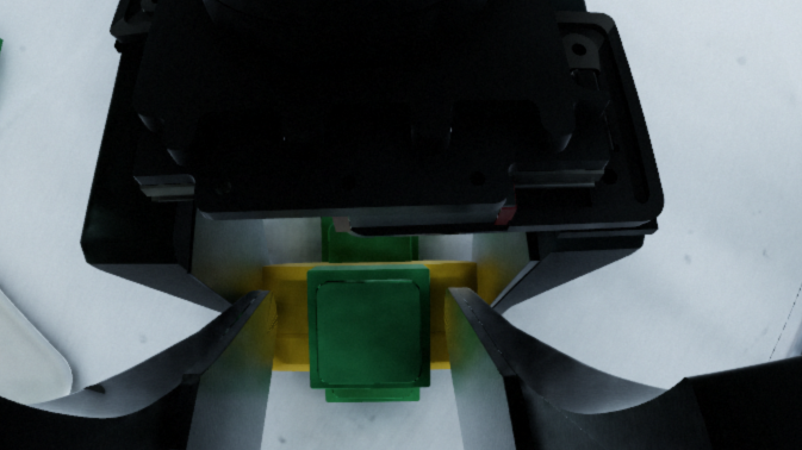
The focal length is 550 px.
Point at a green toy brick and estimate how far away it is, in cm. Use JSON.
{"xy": [381, 332], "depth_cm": 13.7}
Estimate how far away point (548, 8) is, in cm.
9.0
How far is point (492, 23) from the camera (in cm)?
8.9
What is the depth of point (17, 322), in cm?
18.2
